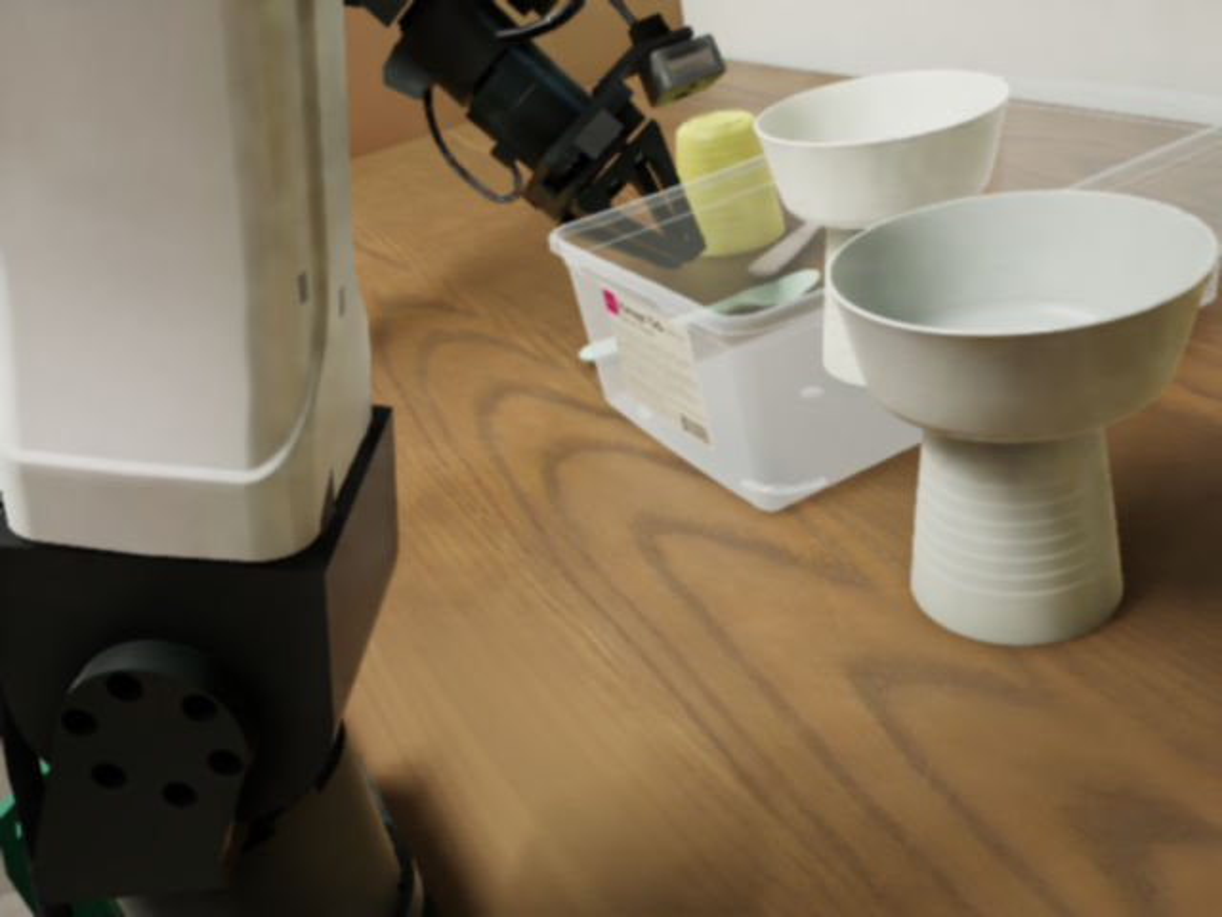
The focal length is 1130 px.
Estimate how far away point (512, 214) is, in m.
0.972
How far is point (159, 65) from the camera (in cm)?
16.3
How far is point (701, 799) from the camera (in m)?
0.369
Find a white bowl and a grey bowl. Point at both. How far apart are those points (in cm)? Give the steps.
White bowl: at (892, 128), depth ≈ 59.3 cm
Grey bowl: at (1039, 293), depth ≈ 41.9 cm
Difference across the image ≈ 11.2 cm
Depth difference = 59.3 − 41.9 = 17.4 cm
Straight-line distance = √(difference across the image² + depth difference²) = √(11.2² + 17.4²) = 20.7 cm
